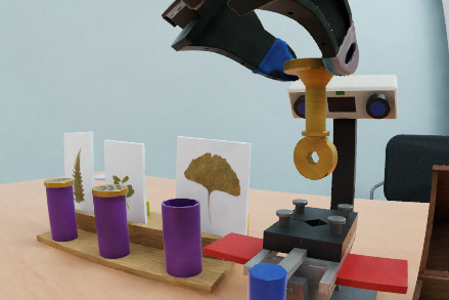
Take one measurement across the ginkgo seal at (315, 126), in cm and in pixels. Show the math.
Physical size ≈ 7.3 cm
Edges: (307, 57), (321, 178)
Size in the image = √((321 − 307)² + (178 − 57)²) = 122 px
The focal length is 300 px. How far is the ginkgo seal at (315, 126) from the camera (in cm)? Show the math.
Depth = focal length × physical size ÷ size in the image = 300 × 7.3 ÷ 122 = 18.0 cm
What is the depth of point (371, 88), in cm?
24.1
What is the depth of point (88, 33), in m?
1.02
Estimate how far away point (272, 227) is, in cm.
17.9
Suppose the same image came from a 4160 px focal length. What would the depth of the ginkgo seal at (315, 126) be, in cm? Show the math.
Depth = focal length × physical size ÷ size in the image = 4160 × 7.3 ÷ 122 = 248.9 cm
